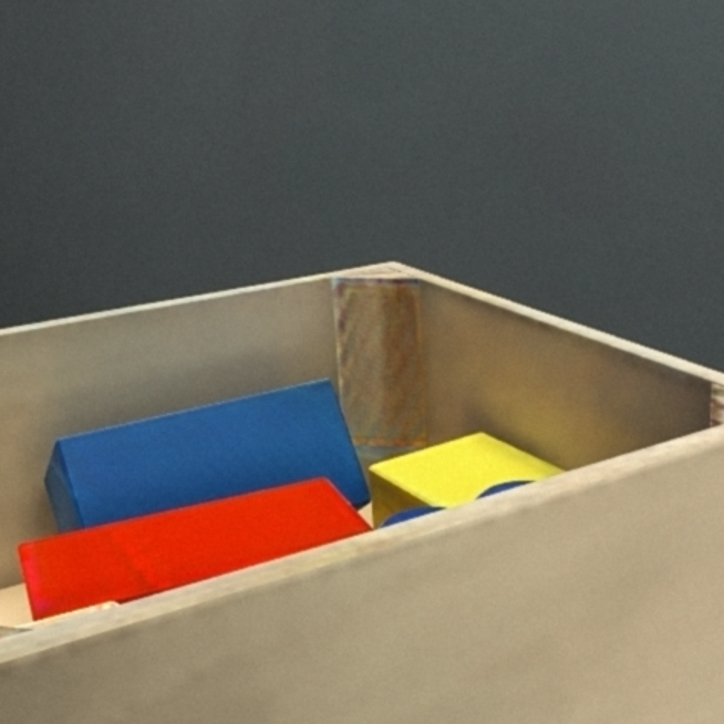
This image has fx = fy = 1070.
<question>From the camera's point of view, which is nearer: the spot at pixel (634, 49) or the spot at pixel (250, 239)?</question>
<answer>The spot at pixel (634, 49).</answer>
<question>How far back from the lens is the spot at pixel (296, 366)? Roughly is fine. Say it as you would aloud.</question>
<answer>Twenty-five centimetres.</answer>
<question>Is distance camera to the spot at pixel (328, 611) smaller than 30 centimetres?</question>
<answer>Yes.</answer>
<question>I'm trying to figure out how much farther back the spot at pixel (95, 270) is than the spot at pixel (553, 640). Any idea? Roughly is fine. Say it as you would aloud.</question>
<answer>One hundred forty-nine centimetres.</answer>
